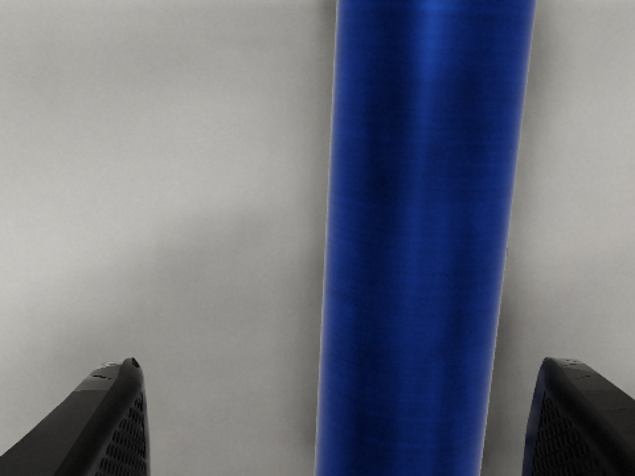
Along the viewing direction, how far away is the point at (36, 179)?
1: 15.0 cm 2: 5.1 cm 3: 8.8 cm 4: 25.6 cm
1

How far back from the lens is the point at (463, 357)?
1: 12.6 cm 2: 7.6 cm 3: 20.9 cm
1

Check: the point at (240, 56) nearer than 23 cm to camera?
1: No 2: Yes
2

depth check: the point at (364, 328) beyond the point at (197, 329)?
1: No 2: Yes
1

How far is the point at (597, 468) from me, looking through this camera?
1: 8.8 cm 2: 15.5 cm
1

Not the pixel distance, the real one: how far is the point at (36, 179) from the point at (240, 56)?
1: 2.5 cm 2: 4.3 cm
2

what depth is the point at (64, 79) at
1: 58.5 cm 2: 7.1 cm 3: 14.4 cm 4: 29.0 cm
3

Can you measure the point at (197, 329) to the point at (64, 79)?
1: 5.1 cm 2: 7.9 cm 3: 12.4 cm
1

